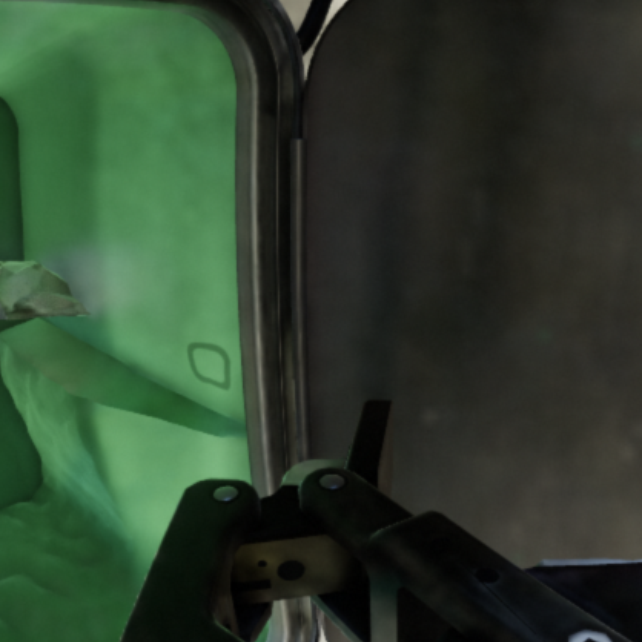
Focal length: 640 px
Find the depth of the spot at (584, 323).
Answer: 0.137m
The spot at (8, 129) to the spot at (608, 284), how far?
Answer: 0.293m
Work out which of the spot at (555, 386) and the spot at (19, 384) is closer to the camera.
Answer: the spot at (555, 386)
